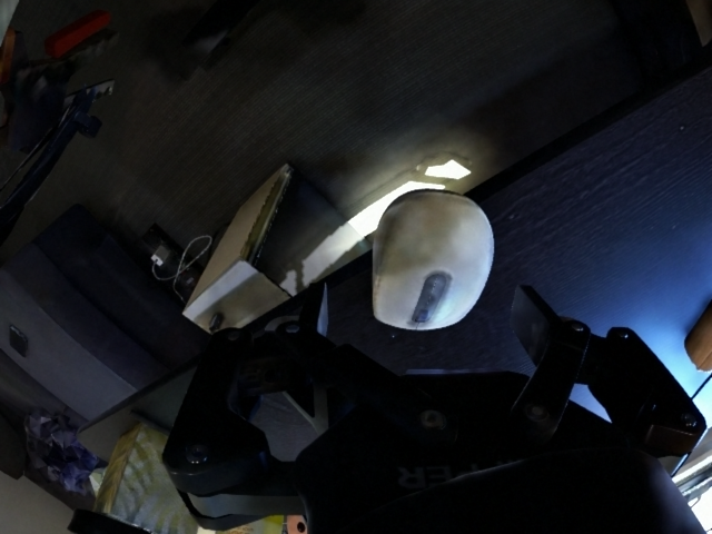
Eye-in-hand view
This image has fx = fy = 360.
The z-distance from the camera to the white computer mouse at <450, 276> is 169mm.
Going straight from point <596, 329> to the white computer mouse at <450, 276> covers 171mm.
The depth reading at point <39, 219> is 1022mm.
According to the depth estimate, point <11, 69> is 132mm from the camera.
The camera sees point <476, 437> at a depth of 73mm.
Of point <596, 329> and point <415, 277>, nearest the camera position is point <415, 277>.
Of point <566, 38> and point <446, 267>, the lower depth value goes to point <446, 267>.
